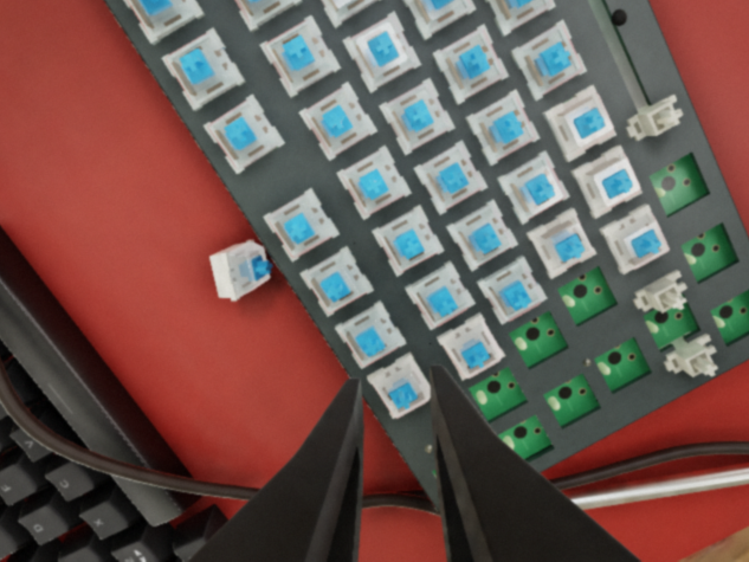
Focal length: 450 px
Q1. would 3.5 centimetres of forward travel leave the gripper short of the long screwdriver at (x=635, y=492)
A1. No.

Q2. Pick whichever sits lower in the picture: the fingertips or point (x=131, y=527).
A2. Point (x=131, y=527).

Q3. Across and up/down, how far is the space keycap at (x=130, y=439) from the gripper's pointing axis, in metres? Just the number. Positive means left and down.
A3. (0.089, 0.046)

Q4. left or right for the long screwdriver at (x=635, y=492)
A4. right

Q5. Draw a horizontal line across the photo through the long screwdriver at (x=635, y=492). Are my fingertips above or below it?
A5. Above.

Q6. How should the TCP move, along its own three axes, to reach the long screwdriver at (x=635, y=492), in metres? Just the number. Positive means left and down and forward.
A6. (-0.086, 0.070, 0.024)

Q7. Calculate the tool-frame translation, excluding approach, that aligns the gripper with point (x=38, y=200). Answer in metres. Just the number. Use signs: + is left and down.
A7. (0.115, -0.030)

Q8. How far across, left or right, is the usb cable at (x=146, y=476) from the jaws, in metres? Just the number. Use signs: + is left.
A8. 0.081

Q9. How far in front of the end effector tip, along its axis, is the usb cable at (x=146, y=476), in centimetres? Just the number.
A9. 1.8

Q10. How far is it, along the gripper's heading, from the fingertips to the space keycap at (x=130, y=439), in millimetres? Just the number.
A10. 26

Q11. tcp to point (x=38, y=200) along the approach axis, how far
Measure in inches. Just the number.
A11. 2.0

